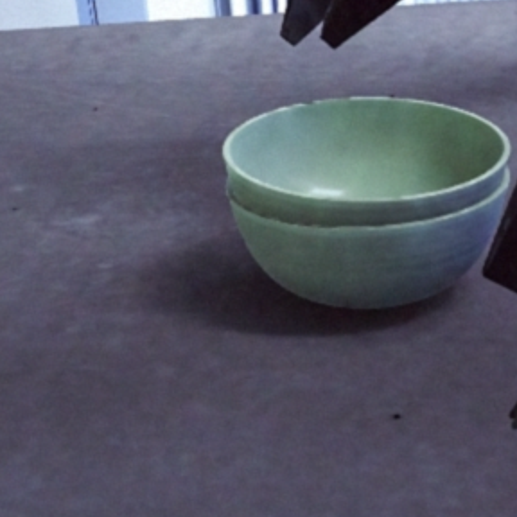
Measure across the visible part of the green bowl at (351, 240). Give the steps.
Physical size ≈ 11.0 cm
Edges: (246, 244), (491, 236)
Size in the image = √((491 − 246)² + (244 − 236)²) = 245 px
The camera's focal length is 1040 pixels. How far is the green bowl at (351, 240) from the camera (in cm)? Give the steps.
Depth = focal length × physical size / size in the image = 1040 × 11.0 / 245 = 46.7 cm
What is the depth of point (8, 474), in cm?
39.9
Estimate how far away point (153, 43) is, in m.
1.075
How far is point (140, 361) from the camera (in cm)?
46.9
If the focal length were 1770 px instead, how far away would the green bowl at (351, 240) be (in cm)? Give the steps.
Depth = focal length × physical size / size in the image = 1770 × 11.0 / 245 = 79.5 cm
